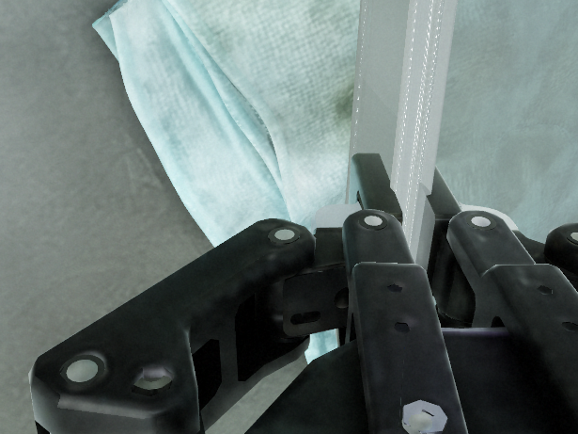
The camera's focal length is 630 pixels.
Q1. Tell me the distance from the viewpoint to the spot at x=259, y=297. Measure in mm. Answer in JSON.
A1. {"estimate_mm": 124}

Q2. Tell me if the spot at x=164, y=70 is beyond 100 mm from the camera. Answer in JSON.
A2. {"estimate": true}

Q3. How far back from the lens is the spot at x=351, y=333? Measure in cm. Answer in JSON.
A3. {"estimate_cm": 10.5}

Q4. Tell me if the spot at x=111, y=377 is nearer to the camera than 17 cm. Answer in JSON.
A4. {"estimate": true}

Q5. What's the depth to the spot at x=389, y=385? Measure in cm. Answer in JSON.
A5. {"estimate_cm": 7.9}

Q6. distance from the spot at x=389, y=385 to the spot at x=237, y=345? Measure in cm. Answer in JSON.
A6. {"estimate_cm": 5.2}

